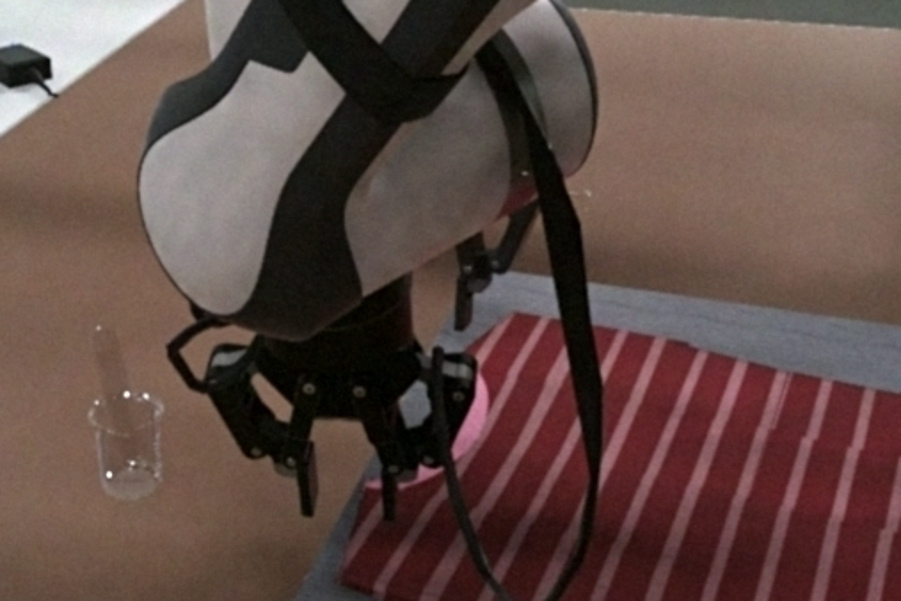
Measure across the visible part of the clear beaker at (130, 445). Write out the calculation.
Physical span ≈ 4.3 cm
Opposite edges: (96, 445), (161, 445)
Span in the image = 161 − 96 = 65 px
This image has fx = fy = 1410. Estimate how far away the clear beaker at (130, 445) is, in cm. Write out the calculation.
Distance from the camera = focal length × physical span / span in the image = 1410 × 4.3 / 65 = 93.3 cm
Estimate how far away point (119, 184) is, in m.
1.432
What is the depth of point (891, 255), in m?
1.259
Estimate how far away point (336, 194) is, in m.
0.434
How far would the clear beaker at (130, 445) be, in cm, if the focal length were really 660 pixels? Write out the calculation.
Distance from the camera = focal length × physical span / span in the image = 660 × 4.3 / 65 = 43.7 cm
